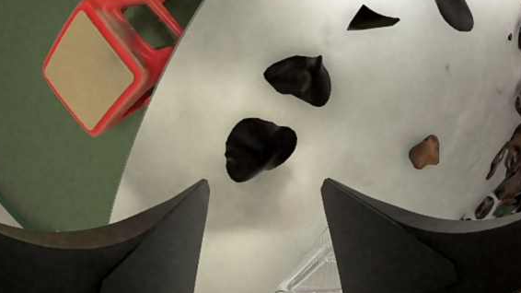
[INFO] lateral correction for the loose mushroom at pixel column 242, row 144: left
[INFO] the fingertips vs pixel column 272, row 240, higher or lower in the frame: higher
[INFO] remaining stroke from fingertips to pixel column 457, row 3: 2 in
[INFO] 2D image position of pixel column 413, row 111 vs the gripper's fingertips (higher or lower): higher
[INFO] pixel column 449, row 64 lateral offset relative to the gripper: right 5 in
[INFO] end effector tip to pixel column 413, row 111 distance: 5 in
